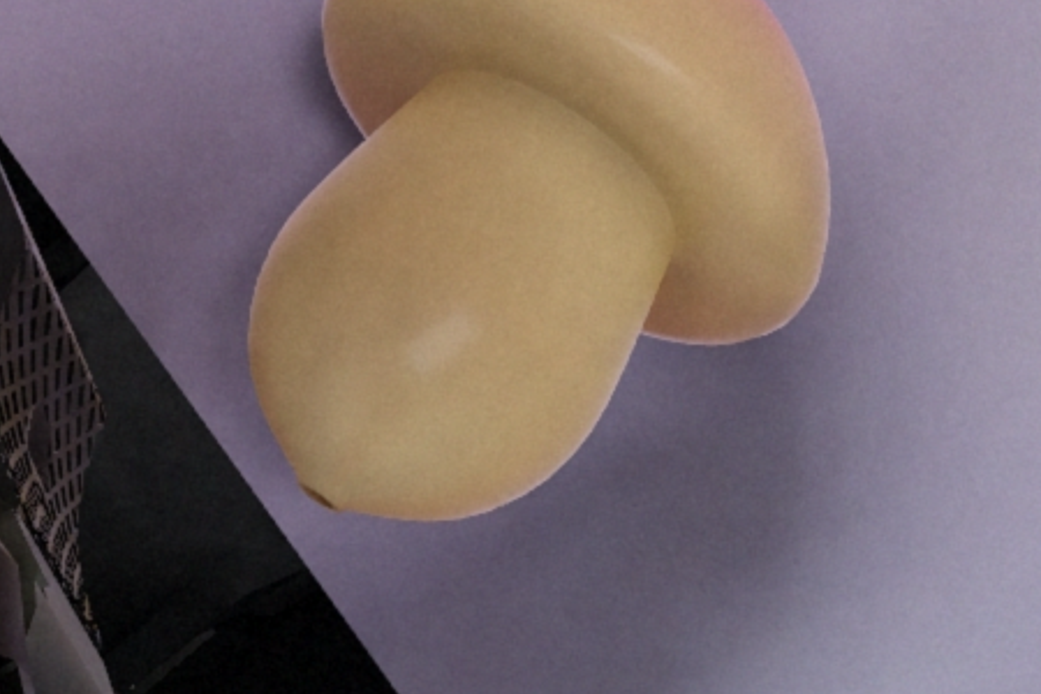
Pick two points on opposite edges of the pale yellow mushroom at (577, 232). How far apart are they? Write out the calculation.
Real span ≈ 5.6 cm
Endpoints: (331, 173), (814, 289)
Span in pixels = √((814 - 331)² + (289 - 173)²) = 497 px
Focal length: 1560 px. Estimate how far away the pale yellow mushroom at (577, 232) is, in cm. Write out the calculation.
Depth = focal length × real span / span in pixels = 1560 × 5.6 / 497 = 17.6 cm
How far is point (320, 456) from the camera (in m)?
0.166
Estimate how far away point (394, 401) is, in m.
0.159
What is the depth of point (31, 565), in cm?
9.3
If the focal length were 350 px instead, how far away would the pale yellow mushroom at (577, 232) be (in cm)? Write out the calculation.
Depth = focal length × real span / span in pixels = 350 × 5.6 / 497 = 3.9 cm
